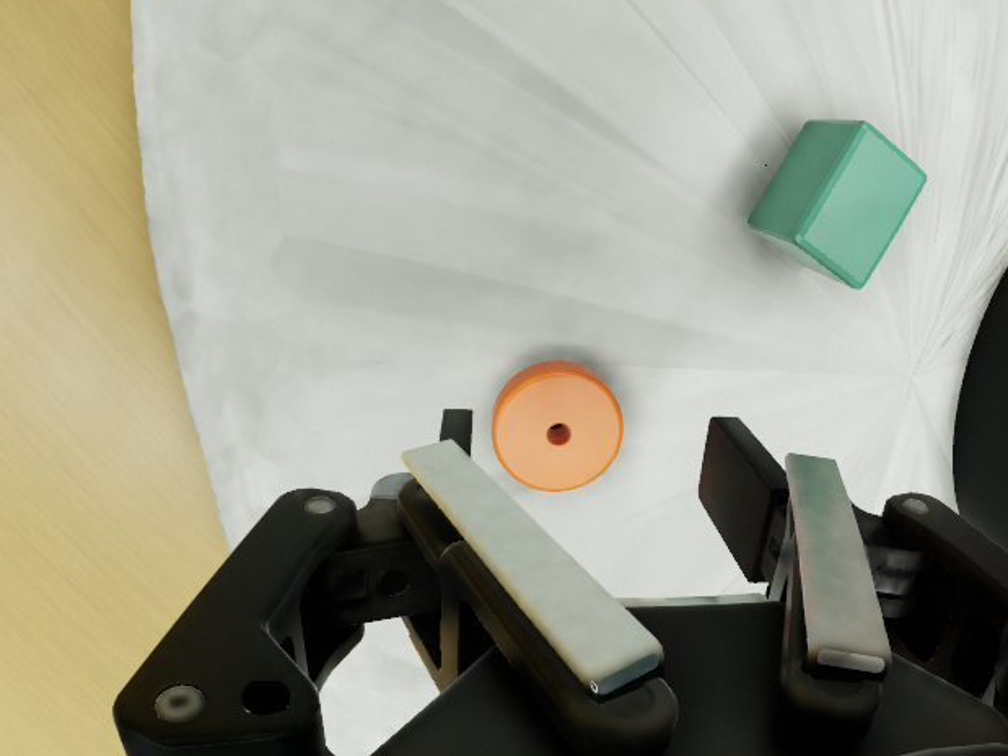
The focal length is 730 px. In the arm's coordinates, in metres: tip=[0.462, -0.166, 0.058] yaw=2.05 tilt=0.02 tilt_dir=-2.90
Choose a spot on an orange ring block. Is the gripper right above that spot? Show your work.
Orange ring block: pixel (578, 386)
Spot straight below the gripper: (577, 409)
Gap right in the picture ≈ 0.000 m
Gap up in the picture ≈ 0.006 m
Picture right, in the arm's axes = (cos(yaw), sin(yaw)) = (cos(2.05), sin(2.05)) = (-0.461, 0.887)
Picture up, in the arm's axes = (-sin(yaw), cos(yaw)) = (-0.887, -0.461)
Move = gap right · picture right + gap up · picture up = 0.000 · (-0.461, 0.887) + 0.006 · (-0.887, -0.461) = (-0.005, -0.003) m
Target = tip + move = (0.462, -0.166) + (-0.005, -0.003) = (0.457, -0.169) m
Distance to move = √((-0.005)² + (-0.003)²) = 0.006 m
Lined up (within 0.02 m)? 0.006 < 0.02, so yes
